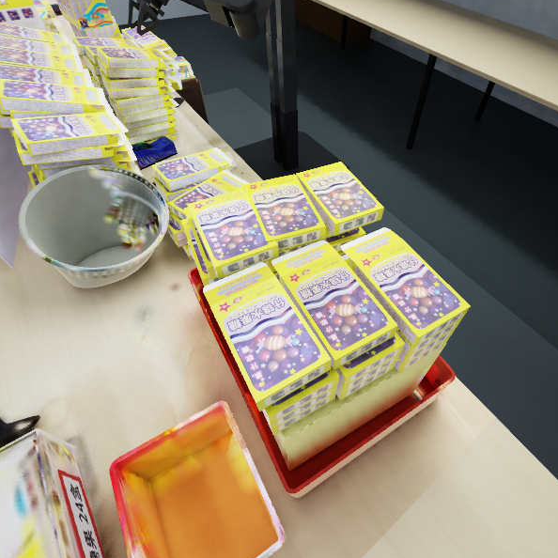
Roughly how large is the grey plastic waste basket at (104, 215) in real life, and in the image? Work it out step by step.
Real span ≈ 26.8 cm
Opposite edges: (54, 267), (132, 172)
Span in pixels = √((132 - 54)² + (267 - 172)²) = 123 px
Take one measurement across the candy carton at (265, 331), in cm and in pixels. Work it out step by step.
Real span ≈ 9.7 cm
Opposite edges: (230, 350), (300, 314)
Span in pixels = √((300 - 230)² + (350 - 314)²) = 79 px
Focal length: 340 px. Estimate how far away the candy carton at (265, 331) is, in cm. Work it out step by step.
Depth = focal length · real span / span in pixels = 340 · 9.7 / 79 = 41.7 cm
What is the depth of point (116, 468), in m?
0.52
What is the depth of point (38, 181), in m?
0.99
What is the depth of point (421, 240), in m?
2.06
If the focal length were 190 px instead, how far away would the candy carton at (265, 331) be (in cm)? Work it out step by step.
Depth = focal length · real span / span in pixels = 190 · 9.7 / 79 = 23.3 cm
